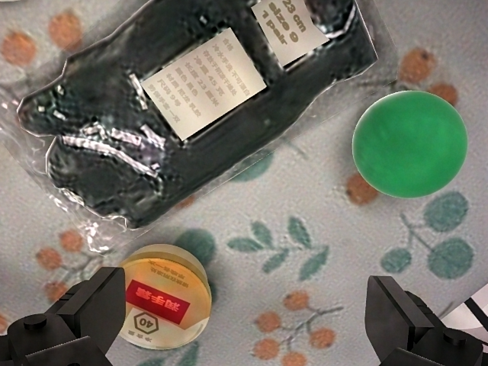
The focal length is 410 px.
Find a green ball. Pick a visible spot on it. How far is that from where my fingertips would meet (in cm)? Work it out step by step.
Where the fingertips would meet: pixel (245, 289), depth ~ 14.9 cm
Green ball: pixel (420, 132), depth ~ 20.5 cm
Ahead = object depth - fingertip depth = 20.5 - 14.9 = 5.6 cm
Right of the fingertips ~ 8.9 cm
Down from the fingertips ~ -6.5 cm
Straight-line distance = sqrt(ahead**2 + right**2 + down**2) = sqrt(5.6**2 + 8.9**2 + (-6.5)**2) = 12.4 cm
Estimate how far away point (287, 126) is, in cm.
24.5
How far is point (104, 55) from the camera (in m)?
0.23
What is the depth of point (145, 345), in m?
0.29
